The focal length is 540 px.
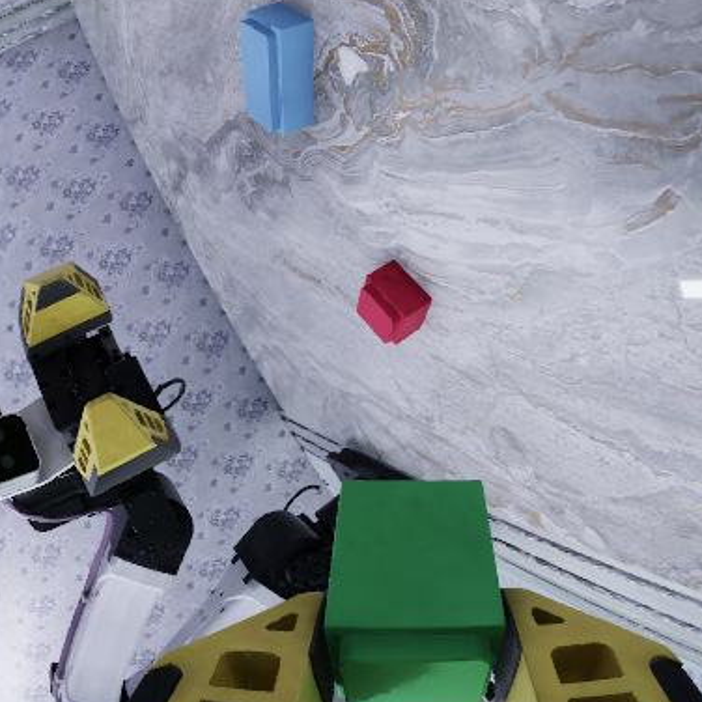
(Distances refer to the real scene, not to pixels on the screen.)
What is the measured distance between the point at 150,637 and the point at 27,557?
23.1 cm

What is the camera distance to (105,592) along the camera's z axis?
381 mm

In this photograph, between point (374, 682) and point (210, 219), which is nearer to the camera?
point (374, 682)

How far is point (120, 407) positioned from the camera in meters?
0.245

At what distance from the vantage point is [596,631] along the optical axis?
0.076m

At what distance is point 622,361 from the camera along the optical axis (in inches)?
7.29

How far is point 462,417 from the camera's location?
32.2 centimetres

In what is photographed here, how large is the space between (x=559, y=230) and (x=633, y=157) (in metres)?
0.045

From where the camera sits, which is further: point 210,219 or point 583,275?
point 210,219

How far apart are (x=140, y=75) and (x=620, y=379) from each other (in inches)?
20.81

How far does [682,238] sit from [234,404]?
709mm

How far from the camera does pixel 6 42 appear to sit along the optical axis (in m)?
0.572

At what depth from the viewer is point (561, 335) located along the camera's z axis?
0.208m

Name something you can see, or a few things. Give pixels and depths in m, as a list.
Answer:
- red toy brick [393, 310]: 0.271 m

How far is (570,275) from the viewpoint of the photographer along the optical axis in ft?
0.608

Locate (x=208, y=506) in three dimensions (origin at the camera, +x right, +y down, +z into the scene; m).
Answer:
(-0.218, 0.233, 0.767)

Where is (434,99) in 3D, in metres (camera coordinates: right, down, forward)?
(0.031, -0.098, 0.191)

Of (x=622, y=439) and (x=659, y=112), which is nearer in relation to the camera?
(x=659, y=112)
